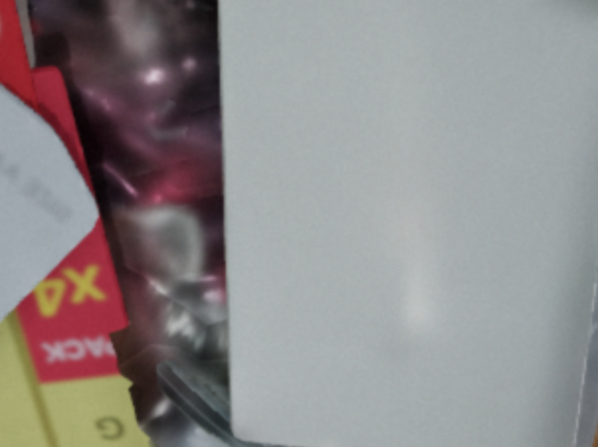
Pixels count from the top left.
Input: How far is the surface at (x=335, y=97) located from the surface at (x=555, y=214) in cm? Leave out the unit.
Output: 2.7
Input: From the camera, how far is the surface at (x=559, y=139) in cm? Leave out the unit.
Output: 11.5
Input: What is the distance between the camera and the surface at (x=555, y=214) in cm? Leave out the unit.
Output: 11.9
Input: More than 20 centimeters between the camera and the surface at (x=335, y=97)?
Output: no
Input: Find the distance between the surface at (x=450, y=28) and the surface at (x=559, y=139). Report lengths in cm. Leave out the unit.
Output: 1.6
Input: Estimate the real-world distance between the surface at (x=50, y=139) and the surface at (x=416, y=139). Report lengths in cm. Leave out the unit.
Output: 4.2
